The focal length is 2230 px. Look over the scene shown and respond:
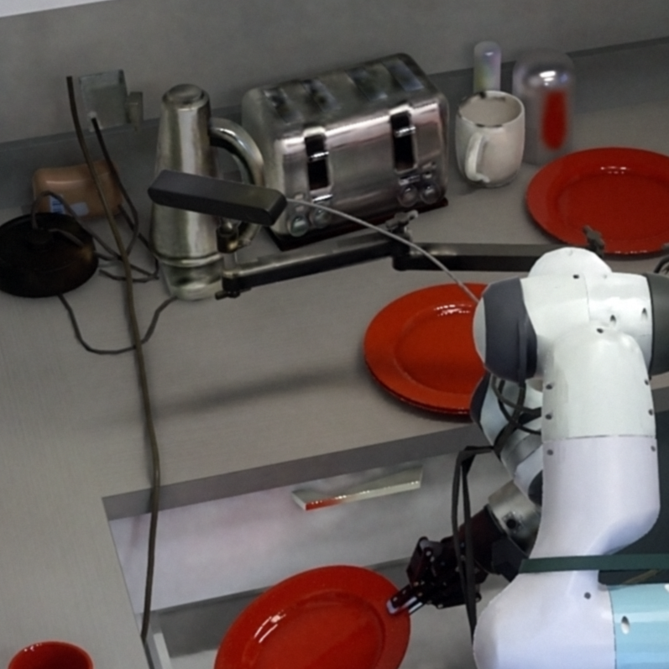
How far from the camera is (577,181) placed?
3194 mm

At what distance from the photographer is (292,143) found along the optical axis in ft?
9.826

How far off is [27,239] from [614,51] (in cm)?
91.9

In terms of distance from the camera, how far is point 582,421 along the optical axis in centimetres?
210.1

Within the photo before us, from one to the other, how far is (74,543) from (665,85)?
4.105ft

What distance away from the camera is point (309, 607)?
280.8 centimetres

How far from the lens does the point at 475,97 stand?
3.191 metres

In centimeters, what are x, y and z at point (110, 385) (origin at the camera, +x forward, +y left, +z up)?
(286.2, 28.8, -6.6)

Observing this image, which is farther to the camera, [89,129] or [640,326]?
[89,129]

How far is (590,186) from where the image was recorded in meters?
3.183

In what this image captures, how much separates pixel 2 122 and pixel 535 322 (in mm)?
1182

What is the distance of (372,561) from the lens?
2.912m

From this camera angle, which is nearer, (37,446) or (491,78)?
(37,446)

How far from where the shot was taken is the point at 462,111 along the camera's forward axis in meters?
3.187

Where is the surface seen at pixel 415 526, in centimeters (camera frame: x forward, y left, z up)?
(289.4, -10.6, -25.0)

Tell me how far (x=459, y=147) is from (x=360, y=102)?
0.192 metres

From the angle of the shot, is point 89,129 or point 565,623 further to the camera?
point 89,129
